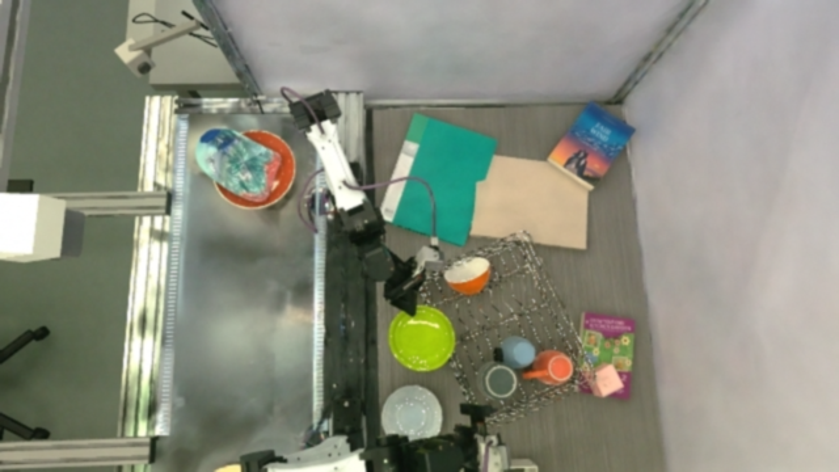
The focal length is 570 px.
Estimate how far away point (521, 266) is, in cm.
149.4
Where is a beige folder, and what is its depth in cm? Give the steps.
Position in the image: (523, 201)
Edge pixels: (476, 194), (587, 208)
Apparent span = √((587 - 476)² + (208 - 194)²) = 112 px
Actual span ≈ 30.2 cm
Distance from the camera = focal length · actual span / apparent span = 570 · 30.2 / 112 = 153.7 cm
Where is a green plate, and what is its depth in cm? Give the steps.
Position in the image: (422, 348)
Edge pixels: (388, 338), (454, 338)
Apparent span = 454 - 388 = 66 px
Actual span ≈ 15.2 cm
Distance from the camera = focal length · actual span / apparent span = 570 · 15.2 / 66 = 131.3 cm
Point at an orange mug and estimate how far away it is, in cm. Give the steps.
Position in the image: (559, 373)
Edge pixels: (545, 382), (553, 350)
Apparent span = √((553 - 545)² + (382 - 350)²) = 33 px
Actual span ≈ 7.9 cm
Distance from the camera = focal length · actual span / apparent span = 570 · 7.9 / 33 = 136.5 cm
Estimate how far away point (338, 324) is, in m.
1.447
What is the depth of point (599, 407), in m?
1.426
